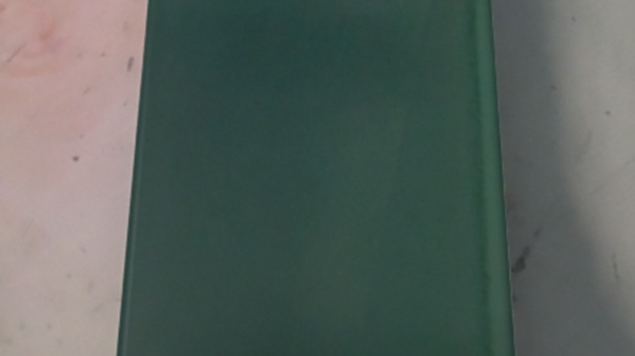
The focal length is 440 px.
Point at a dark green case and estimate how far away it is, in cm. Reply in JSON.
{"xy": [368, 0], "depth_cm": 8.9}
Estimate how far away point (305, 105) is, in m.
0.085
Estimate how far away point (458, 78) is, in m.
0.085
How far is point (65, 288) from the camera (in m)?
0.128
